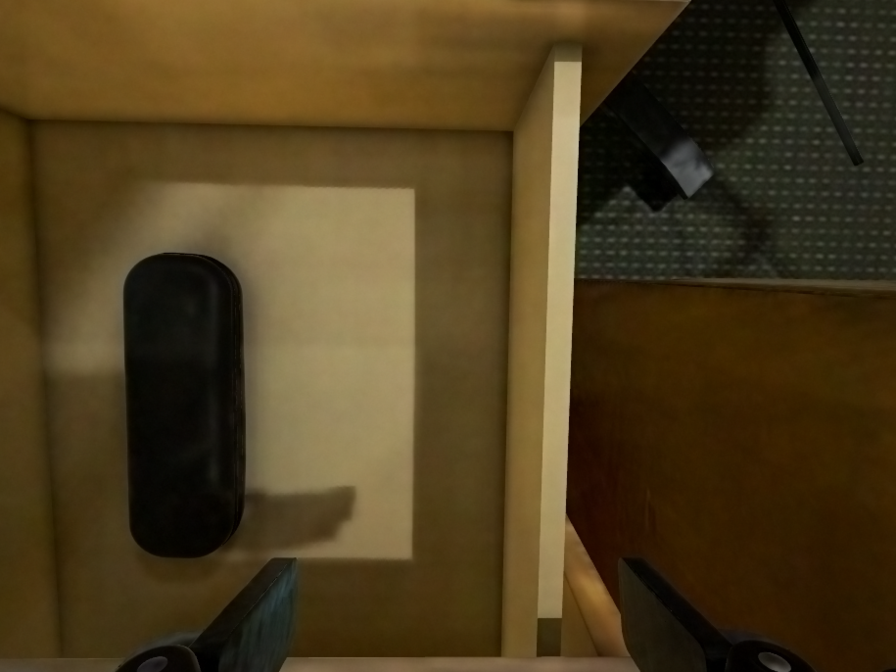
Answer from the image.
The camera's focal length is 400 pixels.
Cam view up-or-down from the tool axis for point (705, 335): up
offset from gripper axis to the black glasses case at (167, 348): left by 0.160 meters, up by 0.071 meters
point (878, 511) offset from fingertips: right by 0.162 meters, up by 0.005 meters, forward by 0.033 meters
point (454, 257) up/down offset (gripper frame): up by 0.132 meters
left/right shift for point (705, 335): right by 0.162 meters
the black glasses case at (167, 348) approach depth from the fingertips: 0.094 meters
